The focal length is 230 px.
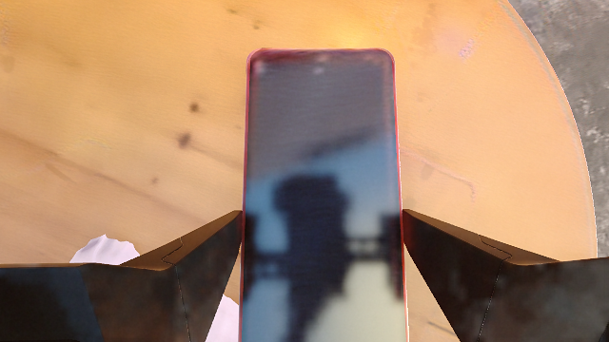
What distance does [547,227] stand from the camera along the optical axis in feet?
0.630

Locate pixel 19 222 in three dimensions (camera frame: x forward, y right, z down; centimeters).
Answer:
(17.5, -22.1, 4.0)

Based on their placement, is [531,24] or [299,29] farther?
[531,24]

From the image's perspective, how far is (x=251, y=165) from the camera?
10.9 cm

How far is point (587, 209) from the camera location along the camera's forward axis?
7.67 inches

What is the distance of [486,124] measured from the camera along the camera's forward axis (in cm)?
19.7

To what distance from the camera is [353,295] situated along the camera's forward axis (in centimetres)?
10.2

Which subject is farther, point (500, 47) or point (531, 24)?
point (531, 24)

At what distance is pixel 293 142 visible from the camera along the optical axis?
4.33 inches

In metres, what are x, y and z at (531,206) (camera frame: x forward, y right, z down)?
(0.193, 0.194, 0.030)

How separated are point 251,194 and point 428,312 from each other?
17.9 cm

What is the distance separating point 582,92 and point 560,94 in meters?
0.991

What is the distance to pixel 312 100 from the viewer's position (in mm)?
113

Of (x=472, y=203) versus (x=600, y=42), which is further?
(x=600, y=42)

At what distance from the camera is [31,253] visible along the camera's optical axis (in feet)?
0.570

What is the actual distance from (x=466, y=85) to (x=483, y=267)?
19.3 centimetres

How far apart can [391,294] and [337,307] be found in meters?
0.025
